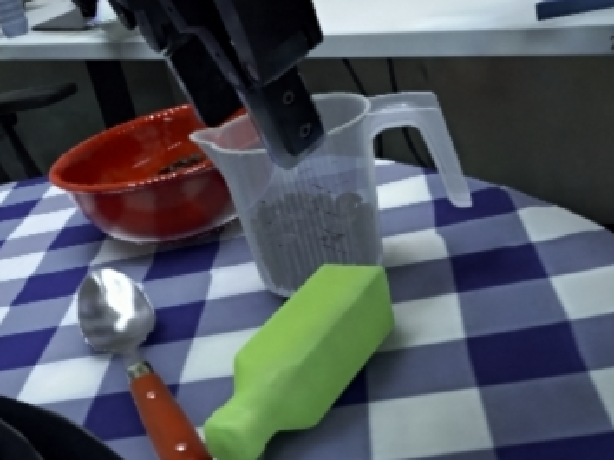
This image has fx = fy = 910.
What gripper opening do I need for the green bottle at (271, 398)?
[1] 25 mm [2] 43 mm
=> [2] 43 mm
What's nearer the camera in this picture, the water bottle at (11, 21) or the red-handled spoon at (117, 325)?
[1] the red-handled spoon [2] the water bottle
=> [1] the red-handled spoon
